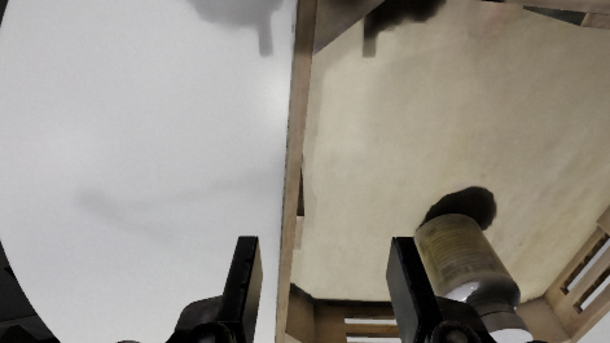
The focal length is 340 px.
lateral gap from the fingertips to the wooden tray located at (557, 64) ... Right: 14.6 centimetres.
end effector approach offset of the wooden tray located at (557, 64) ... 12.4 centimetres.
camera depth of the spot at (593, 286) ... 30.0 centimetres.
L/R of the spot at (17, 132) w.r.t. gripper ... Left.
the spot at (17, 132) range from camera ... 23.0 centimetres.
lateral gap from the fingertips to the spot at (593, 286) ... Right: 24.2 centimetres.
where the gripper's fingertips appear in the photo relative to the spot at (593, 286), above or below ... Above.
